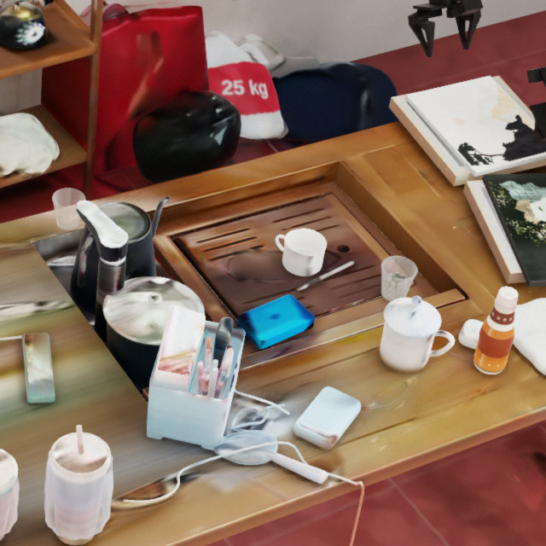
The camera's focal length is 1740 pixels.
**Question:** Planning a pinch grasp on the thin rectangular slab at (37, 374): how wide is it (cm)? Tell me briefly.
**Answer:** Probably around 4 centimeters.

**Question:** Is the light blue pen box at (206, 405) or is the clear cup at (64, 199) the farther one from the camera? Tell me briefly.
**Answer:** The clear cup is the more distant one.

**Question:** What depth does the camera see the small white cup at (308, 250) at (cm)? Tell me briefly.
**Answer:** Around 320 centimeters.

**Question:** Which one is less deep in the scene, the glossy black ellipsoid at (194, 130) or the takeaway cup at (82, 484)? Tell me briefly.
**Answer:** I'd say the takeaway cup.

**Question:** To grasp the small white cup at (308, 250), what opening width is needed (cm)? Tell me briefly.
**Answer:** Around 8 centimeters across.

